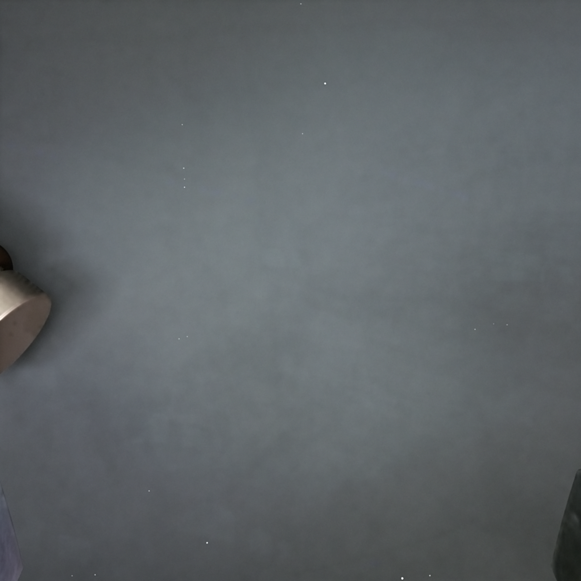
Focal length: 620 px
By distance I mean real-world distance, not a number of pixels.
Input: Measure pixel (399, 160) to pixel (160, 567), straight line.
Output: 22.9 centimetres
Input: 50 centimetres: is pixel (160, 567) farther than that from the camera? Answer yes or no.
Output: No
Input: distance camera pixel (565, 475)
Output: 29.0 centimetres
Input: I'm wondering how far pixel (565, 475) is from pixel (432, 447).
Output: 6.2 centimetres
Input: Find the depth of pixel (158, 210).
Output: 30.1 centimetres
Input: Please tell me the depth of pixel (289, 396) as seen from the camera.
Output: 29.9 centimetres
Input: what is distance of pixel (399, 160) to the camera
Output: 28.9 centimetres
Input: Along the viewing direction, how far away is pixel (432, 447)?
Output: 29.5 centimetres
